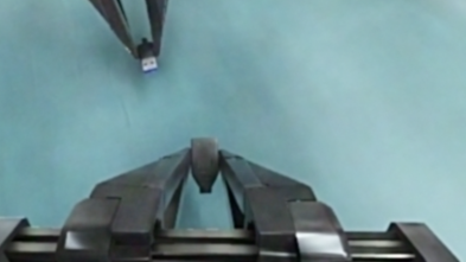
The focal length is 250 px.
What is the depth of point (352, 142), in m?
0.205
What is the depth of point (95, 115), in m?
0.236
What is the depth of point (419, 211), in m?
0.180
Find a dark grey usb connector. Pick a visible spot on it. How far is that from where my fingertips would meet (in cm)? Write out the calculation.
Where the fingertips would meet: pixel (204, 156), depth ~ 16.4 cm
Dark grey usb connector: pixel (203, 171), depth ~ 15.6 cm
Forward = object depth - fingertip depth = 15.6 - 16.4 = -0.8 cm
Right of the fingertips ~ -0.1 cm
Down from the fingertips ~ 0.9 cm
Straight-line distance = sqrt(forward**2 + right**2 + down**2) = sqrt((-0.8)**2 + (-0.1)**2 + 0.9**2) = 1.2 cm
